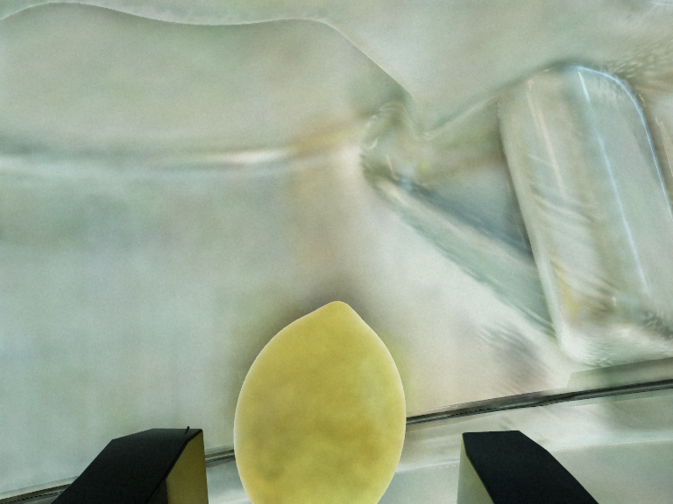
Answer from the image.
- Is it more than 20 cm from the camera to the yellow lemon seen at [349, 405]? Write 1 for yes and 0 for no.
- 0
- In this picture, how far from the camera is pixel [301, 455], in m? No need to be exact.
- Around 0.11 m.
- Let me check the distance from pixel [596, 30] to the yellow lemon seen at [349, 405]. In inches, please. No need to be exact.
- About 4 in, straight-line.
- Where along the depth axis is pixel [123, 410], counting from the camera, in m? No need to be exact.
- Depth: 0.14 m.
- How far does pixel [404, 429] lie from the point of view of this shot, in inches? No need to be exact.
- The depth is 5 in.
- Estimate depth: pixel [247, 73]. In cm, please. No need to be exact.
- That's 13 cm.
